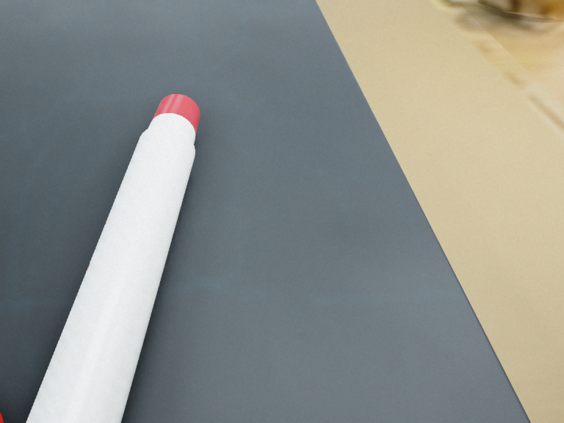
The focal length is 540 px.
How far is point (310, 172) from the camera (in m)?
0.161
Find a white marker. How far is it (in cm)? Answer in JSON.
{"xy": [84, 395], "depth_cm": 9.4}
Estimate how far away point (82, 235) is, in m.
0.142
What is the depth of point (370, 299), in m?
0.128
